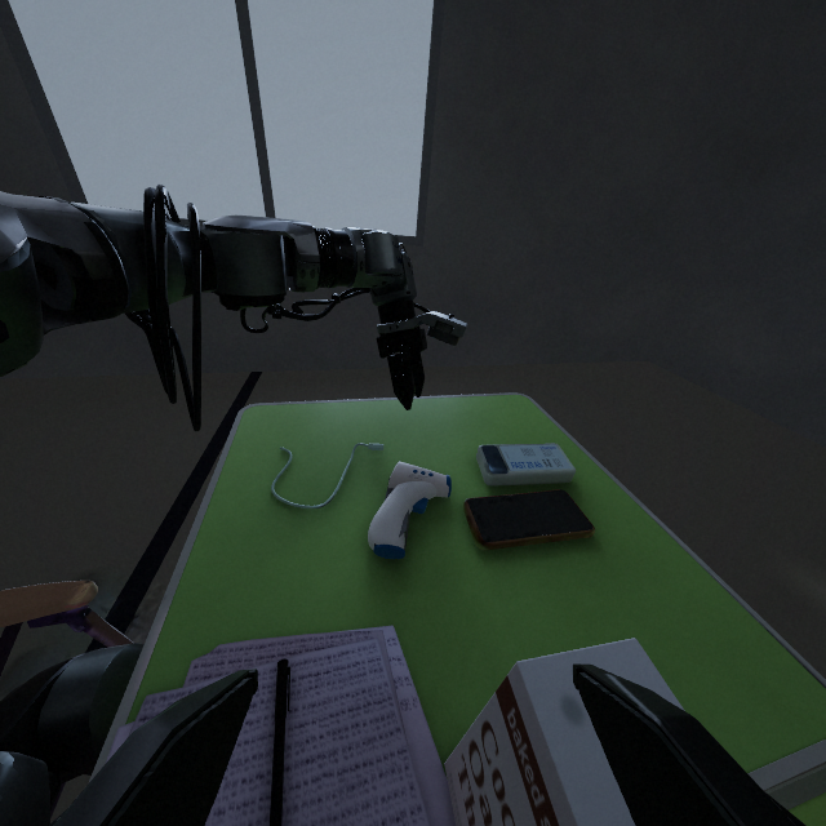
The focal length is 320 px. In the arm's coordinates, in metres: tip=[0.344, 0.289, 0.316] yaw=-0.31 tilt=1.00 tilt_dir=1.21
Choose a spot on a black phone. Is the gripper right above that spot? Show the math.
Black phone: at (546, 516)
Where the gripper would land: (386, 816)
Offset right in the picture ≈ 0.199 m
Offset up in the picture ≈ 0.253 m
Picture right, in the arm's axes = (cos(yaw), sin(yaw)) = (cos(-0.31), sin(-0.31)) = (0.952, -0.305)
Picture up, in the arm's axes = (-sin(yaw), cos(yaw)) = (0.305, 0.952)
Move = offset right × picture right + offset up × picture up = 0.199 × (0.952, -0.305) + 0.253 × (0.305, 0.952) = (0.267, 0.180) m
Goal = tip + move = (0.344, 0.289) + (0.267, 0.180) = (0.611, 0.469) m
Distance to move = √(0.267² + 0.180²) = 0.322 m
Lined up (within 0.02 m)? 0.322 ≥ 0.02, so no
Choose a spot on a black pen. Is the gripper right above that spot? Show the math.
Black pen: at (276, 809)
Where the gripper would land: (386, 816)
Offset right in the picture ≈ -0.071 m
Offset up in the picture ≈ 0.001 m
Picture right, in the arm's axes = (cos(yaw), sin(yaw)) = (cos(-0.31), sin(-0.31)) = (0.952, -0.305)
Picture up, in the arm's axes = (-sin(yaw), cos(yaw)) = (0.305, 0.952)
Move = offset right × picture right + offset up × picture up = -0.071 × (0.952, -0.305) + 0.001 × (0.305, 0.952) = (-0.067, 0.023) m
Goal = tip + move = (0.344, 0.289) + (-0.067, 0.023) = (0.277, 0.312) m
Distance to move = √((-0.067)² + 0.023²) = 0.071 m
Lined up (within 0.02 m)? 0.071 ≥ 0.02, so no
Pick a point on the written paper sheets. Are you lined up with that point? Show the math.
Written paper sheets: at (365, 753)
Where the gripper would land: (386, 816)
Offset right in the picture ≈ -0.018 m
Offset up in the picture ≈ 0.029 m
Picture right, in the arm's axes = (cos(yaw), sin(yaw)) = (cos(-0.31), sin(-0.31)) = (0.952, -0.305)
Picture up, in the arm's axes = (-sin(yaw), cos(yaw)) = (0.305, 0.952)
Move = offset right × picture right + offset up × picture up = -0.018 × (0.952, -0.305) + 0.029 × (0.305, 0.952) = (-0.008, 0.033) m
Goal = tip + move = (0.344, 0.289) + (-0.008, 0.033) = (0.336, 0.322) m
Distance to move = √((-0.008)² + 0.033²) = 0.034 m
Lined up (within 0.02 m)? 0.034 ≥ 0.02, so no
